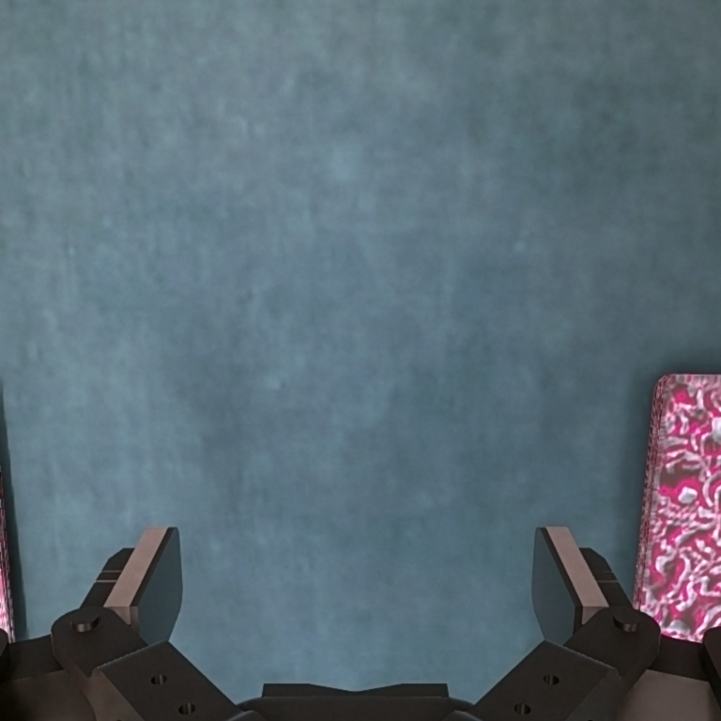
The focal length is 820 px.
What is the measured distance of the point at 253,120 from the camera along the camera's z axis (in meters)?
0.207

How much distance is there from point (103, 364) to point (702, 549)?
0.173 metres

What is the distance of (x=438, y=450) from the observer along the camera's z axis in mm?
229

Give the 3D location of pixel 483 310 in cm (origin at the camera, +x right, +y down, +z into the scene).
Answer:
(3.3, -1.3, 21.9)

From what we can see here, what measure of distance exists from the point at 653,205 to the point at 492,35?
60mm

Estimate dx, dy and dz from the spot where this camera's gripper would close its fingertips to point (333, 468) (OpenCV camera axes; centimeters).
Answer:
(-0.7, -1.7, 2.7)

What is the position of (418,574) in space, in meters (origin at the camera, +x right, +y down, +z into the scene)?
(0.017, 0.062, 0.239)

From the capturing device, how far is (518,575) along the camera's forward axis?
0.785 feet

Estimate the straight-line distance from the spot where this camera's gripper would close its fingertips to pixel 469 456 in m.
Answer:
0.045

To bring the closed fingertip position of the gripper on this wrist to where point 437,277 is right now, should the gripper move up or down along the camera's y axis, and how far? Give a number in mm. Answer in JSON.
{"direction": "up", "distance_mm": 69}

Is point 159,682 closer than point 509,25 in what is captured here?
Yes

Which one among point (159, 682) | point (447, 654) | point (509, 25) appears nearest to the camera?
point (159, 682)

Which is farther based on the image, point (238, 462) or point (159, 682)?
point (238, 462)

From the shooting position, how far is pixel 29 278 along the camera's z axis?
0.713ft

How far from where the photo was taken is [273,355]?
0.223m

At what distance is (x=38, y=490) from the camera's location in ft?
0.763

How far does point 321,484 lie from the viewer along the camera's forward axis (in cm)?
23.2

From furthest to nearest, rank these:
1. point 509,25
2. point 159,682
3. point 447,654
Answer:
1. point 447,654
2. point 509,25
3. point 159,682

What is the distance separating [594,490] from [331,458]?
75 mm

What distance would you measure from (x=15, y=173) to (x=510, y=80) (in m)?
0.128

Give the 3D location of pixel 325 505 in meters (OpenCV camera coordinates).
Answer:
(-0.010, 0.041, 0.234)

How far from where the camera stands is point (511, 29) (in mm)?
202

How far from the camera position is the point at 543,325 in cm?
22.0

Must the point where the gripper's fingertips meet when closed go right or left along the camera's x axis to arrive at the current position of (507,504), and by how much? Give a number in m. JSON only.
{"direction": "right", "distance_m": 0.043}

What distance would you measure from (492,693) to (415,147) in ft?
0.439

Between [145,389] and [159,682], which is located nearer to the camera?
[159,682]

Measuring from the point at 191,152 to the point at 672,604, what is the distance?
0.181 meters
